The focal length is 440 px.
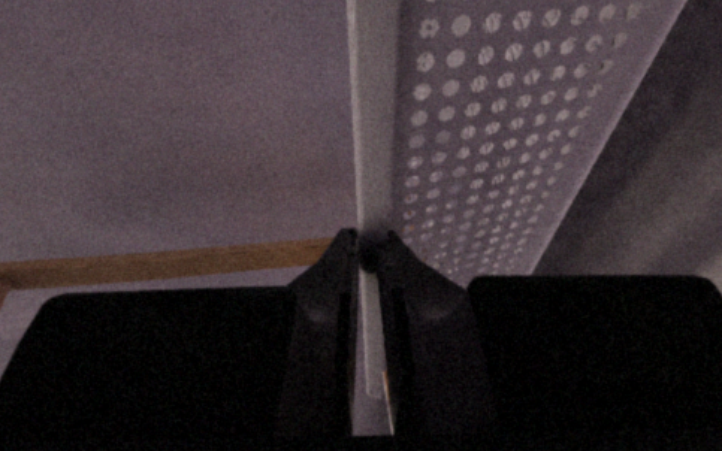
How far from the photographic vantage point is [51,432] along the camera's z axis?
0.100 ft

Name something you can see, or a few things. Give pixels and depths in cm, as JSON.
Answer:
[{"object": "wooden clothes rack", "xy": [305, 251], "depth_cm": 67.0}]

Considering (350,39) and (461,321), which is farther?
(350,39)

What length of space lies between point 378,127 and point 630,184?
15.0 centimetres

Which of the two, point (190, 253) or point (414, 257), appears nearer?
point (414, 257)

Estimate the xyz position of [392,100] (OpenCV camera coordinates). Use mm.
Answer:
(7, -26, 94)

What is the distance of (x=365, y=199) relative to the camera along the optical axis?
0.395ft

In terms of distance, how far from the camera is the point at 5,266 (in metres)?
0.611

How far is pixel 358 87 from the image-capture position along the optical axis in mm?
93

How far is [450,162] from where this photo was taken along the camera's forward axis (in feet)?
0.446

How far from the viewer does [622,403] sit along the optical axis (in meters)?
0.031

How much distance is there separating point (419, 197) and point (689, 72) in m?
0.114

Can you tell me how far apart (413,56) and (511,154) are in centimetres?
5.6

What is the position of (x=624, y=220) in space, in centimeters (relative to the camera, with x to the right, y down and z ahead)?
(12.0, -0.2, 20.0)

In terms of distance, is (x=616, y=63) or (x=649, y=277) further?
(x=616, y=63)

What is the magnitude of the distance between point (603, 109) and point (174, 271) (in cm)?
63.3

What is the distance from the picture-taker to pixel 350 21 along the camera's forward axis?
8.3cm

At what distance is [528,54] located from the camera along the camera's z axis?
0.368 feet
